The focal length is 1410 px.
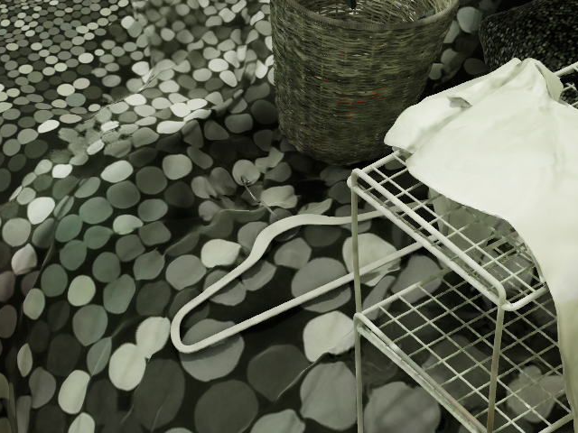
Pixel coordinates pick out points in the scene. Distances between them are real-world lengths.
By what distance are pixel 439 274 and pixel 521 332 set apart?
19.7cm

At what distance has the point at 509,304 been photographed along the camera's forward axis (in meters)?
1.242

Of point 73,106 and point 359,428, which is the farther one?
point 73,106

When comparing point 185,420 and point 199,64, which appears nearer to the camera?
point 185,420

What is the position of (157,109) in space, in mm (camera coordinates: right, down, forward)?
(-190, -154, 2039)

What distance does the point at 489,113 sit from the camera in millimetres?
1380

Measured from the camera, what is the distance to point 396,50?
1.814m

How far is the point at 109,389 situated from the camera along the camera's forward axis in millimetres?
1711

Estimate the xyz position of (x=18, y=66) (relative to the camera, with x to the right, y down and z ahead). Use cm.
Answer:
(-41.0, -22.8, 213.9)

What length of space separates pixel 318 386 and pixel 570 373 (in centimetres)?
42.0

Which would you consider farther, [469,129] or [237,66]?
[237,66]

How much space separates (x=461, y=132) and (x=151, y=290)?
548 mm

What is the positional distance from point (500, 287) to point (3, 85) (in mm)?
1090

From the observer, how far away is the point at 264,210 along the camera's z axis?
1.867 m

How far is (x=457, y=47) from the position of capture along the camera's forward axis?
7.075 ft

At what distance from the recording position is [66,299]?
1.814m

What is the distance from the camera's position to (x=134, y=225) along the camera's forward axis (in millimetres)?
1849
